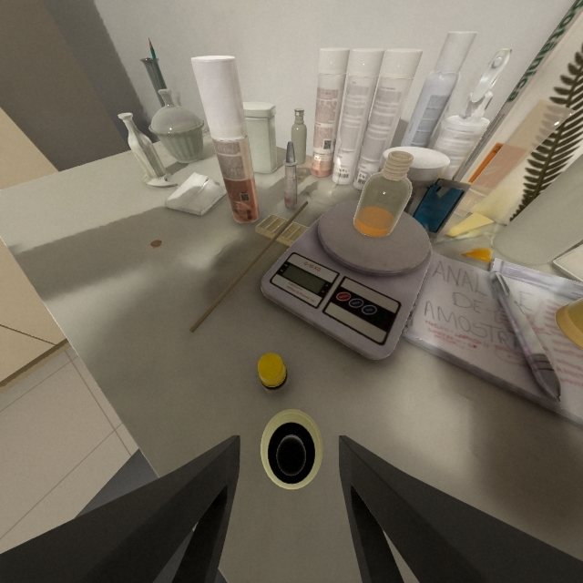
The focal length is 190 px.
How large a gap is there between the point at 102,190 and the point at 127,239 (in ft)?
0.685

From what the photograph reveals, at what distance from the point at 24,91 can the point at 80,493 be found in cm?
183.0

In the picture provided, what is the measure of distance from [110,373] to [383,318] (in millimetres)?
287

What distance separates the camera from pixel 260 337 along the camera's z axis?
0.705ft

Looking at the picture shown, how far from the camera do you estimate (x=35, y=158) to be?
24.25 inches

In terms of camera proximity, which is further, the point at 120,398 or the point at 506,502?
the point at 120,398

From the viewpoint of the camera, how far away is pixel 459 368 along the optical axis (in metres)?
0.194

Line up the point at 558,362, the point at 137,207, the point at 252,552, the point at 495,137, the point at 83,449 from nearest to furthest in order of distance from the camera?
the point at 252,552
the point at 558,362
the point at 495,137
the point at 137,207
the point at 83,449

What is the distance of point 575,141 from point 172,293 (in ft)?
1.944

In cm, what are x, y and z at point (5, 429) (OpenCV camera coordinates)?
(-115.0, 55.6, 77.1)

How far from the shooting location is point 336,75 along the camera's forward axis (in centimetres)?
31.2

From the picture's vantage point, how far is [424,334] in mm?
205

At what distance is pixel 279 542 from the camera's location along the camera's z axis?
0.130 meters

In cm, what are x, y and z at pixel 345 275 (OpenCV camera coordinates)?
(6.7, -2.0, 23.5)

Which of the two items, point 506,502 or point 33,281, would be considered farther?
point 33,281

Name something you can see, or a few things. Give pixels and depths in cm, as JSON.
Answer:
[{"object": "digital kitchen scale", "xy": [340, 271], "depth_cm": 23.8}, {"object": "white-capped bottle", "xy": [328, 103], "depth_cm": 33.9}]

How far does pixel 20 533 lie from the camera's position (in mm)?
612

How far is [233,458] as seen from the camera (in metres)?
0.067
